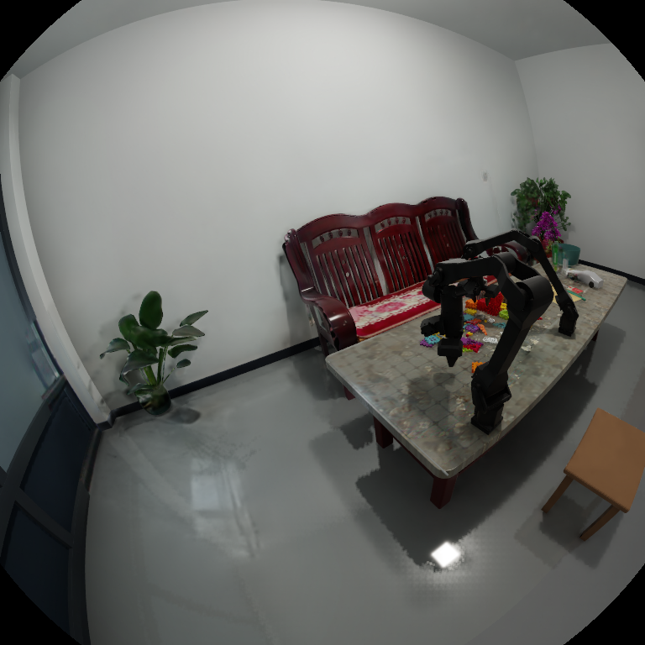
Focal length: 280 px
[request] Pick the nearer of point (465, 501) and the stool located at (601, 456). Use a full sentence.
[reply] Of the two, point (465, 501) and the stool located at (601, 456), the one nearest the camera is the stool located at (601, 456).
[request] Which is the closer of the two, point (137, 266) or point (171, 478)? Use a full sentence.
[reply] In the comparison between point (137, 266) and point (171, 478), the closer to the camera is point (171, 478).
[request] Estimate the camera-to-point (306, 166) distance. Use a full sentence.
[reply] The distance between the lens and point (306, 166) is 1625 mm.
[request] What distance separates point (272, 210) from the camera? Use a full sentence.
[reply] Seen from the camera, point (272, 210) lies at a depth of 1653 mm.
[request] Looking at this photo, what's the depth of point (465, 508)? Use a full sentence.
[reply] In camera coordinates, point (465, 508) has a depth of 755 mm.
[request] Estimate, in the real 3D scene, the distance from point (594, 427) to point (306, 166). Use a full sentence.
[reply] The distance separating point (594, 427) and point (306, 166) is roughly 2016 mm.
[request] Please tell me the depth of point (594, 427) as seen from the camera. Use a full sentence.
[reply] The range from the camera to point (594, 427) is 564 mm.
